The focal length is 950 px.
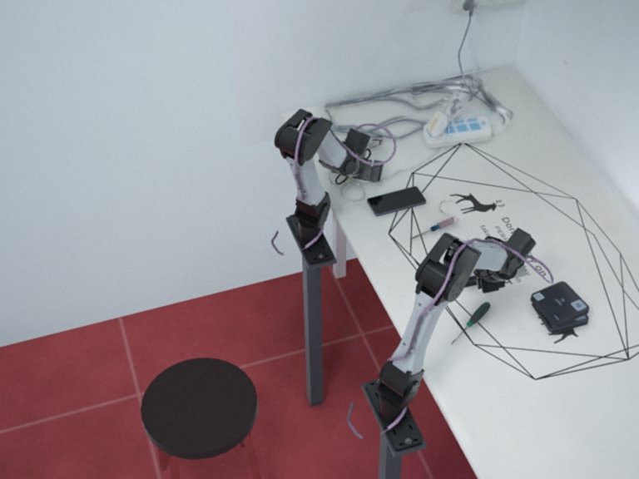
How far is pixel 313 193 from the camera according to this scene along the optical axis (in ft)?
8.194

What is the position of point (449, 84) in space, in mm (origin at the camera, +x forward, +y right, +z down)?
(3103, 424, -506)

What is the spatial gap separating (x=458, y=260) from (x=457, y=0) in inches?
47.67

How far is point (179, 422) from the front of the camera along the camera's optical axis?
2574 millimetres

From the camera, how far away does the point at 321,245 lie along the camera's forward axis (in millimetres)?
2611

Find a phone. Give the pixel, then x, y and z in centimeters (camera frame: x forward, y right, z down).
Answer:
(394,205), at (272.4, 21.5, -9.6)

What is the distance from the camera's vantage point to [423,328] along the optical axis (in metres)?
2.065

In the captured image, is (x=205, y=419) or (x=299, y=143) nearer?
(x=299, y=143)

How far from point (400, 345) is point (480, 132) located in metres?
1.041

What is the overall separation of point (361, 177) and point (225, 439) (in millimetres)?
825

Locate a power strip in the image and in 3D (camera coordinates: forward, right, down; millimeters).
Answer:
(458, 131), at (2931, 426, -332)

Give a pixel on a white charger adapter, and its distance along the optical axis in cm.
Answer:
[433,126], 290.0 cm

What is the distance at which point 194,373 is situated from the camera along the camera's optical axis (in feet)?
8.825

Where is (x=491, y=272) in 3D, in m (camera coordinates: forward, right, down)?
(2.300, 0.415, 0.079)

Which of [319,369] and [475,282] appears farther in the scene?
[319,369]

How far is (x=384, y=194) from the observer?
2761 millimetres

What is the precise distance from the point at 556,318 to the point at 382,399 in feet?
1.692

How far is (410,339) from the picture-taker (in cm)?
208.8

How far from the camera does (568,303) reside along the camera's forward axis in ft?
7.891

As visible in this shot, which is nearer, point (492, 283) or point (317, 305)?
point (492, 283)
